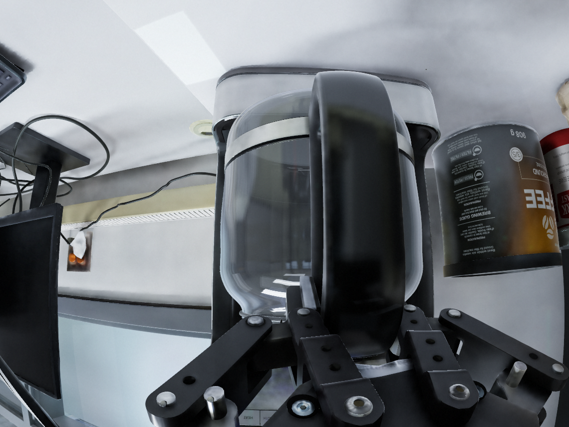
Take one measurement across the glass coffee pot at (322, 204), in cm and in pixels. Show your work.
True size ~ 12.8 cm
Opposite edges: (221, 214), (421, 217)
Size in pixels = sqrt((421 - 221)**2 + (217 - 214)**2) = 200 px
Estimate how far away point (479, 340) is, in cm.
9.6
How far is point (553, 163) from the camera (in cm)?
29.4
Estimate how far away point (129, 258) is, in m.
0.769
